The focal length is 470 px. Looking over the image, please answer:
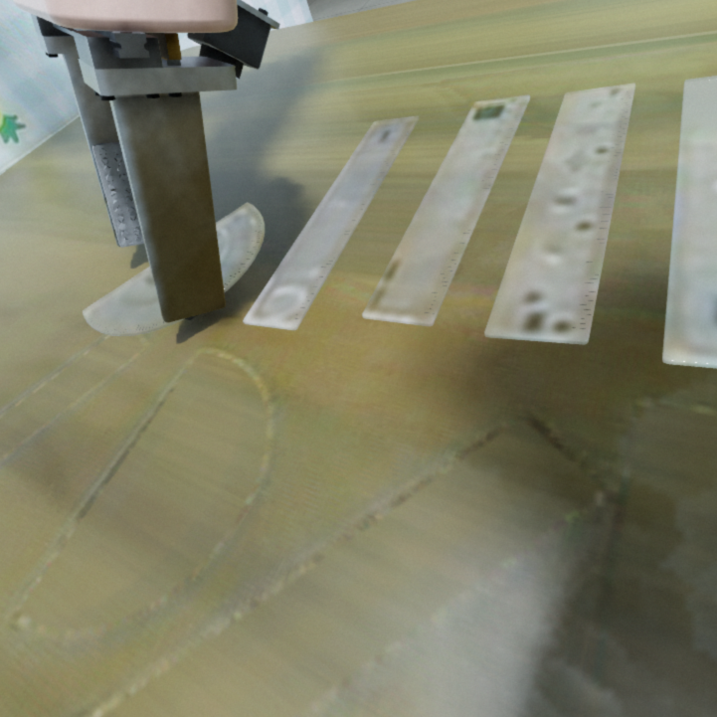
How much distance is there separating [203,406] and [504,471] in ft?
0.360

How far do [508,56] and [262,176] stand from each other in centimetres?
16.6

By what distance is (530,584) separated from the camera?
10.9 centimetres

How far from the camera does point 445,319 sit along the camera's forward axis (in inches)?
6.56

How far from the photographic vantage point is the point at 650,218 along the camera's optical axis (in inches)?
6.62

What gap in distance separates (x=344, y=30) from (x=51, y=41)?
0.296m

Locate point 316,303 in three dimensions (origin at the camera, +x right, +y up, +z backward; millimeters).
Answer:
(-17, 23, -192)

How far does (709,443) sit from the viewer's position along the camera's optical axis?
11.7 cm

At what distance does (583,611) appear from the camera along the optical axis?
0.103m

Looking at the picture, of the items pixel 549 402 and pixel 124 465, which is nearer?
pixel 549 402

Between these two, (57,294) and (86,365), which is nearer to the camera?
(86,365)

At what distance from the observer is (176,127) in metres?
0.151

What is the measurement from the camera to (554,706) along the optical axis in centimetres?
9.5

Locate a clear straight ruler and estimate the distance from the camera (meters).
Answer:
[437,233], 0.194 meters

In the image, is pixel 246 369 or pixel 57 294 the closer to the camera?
pixel 246 369

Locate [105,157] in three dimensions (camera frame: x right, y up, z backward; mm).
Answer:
(-118, 94, -217)

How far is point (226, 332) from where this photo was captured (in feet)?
0.650

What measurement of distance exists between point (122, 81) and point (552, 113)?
19.6 centimetres
